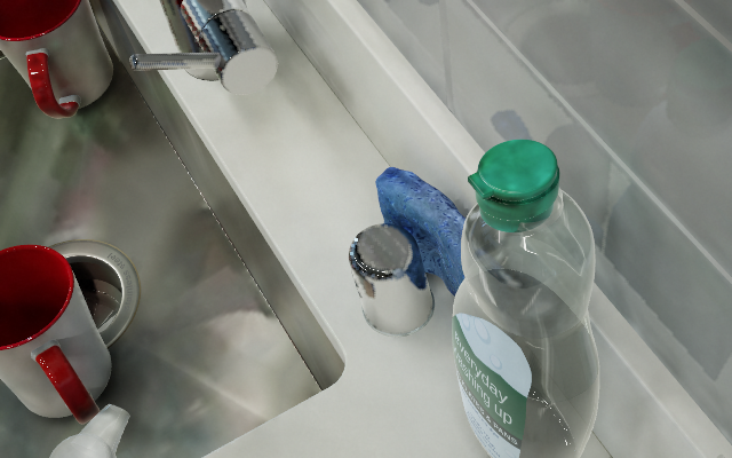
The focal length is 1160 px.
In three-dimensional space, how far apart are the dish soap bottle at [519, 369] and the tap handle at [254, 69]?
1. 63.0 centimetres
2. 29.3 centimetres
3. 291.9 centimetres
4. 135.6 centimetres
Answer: 2. 29.3 centimetres
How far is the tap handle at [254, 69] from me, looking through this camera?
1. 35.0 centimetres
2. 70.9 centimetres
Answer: 2. 70.9 centimetres
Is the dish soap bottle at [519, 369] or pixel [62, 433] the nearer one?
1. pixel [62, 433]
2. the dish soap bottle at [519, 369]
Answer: 2. the dish soap bottle at [519, 369]
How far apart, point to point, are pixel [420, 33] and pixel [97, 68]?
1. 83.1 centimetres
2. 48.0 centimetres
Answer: 2. 48.0 centimetres
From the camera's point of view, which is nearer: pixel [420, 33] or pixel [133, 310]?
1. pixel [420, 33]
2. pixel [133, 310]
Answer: 1. pixel [420, 33]
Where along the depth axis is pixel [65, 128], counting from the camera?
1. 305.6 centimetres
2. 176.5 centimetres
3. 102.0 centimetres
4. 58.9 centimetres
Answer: 3. 102.0 centimetres
